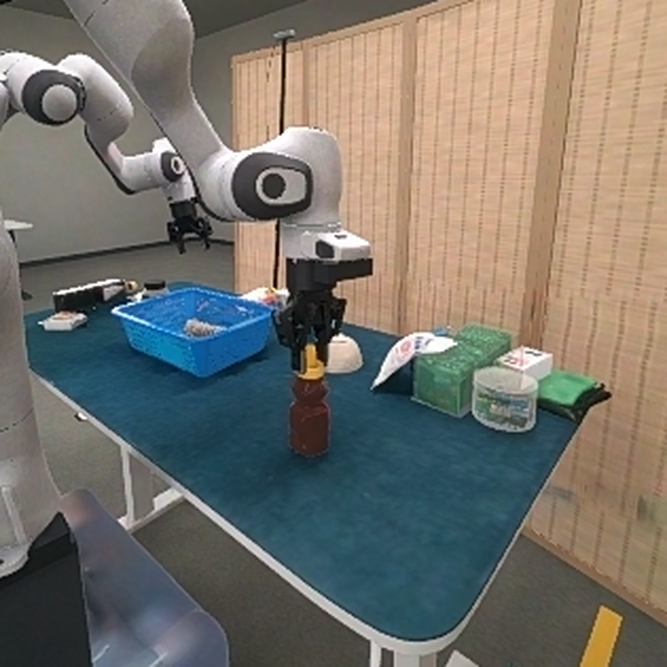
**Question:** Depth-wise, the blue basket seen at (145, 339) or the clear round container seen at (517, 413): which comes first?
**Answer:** clear round container

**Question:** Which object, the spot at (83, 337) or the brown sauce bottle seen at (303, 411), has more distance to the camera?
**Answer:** spot at (83, 337)

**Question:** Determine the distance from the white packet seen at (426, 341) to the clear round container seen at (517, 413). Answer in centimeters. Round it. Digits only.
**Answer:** 19

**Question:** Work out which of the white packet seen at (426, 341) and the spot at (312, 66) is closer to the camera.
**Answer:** white packet seen at (426, 341)

